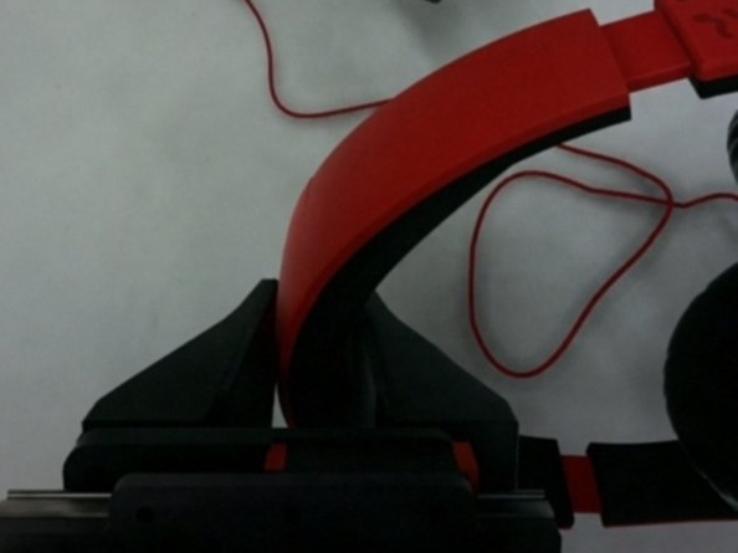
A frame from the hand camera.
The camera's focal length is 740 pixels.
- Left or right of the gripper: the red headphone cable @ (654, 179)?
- Right.
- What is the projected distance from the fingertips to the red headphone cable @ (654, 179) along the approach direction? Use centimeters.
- 16.4 cm.
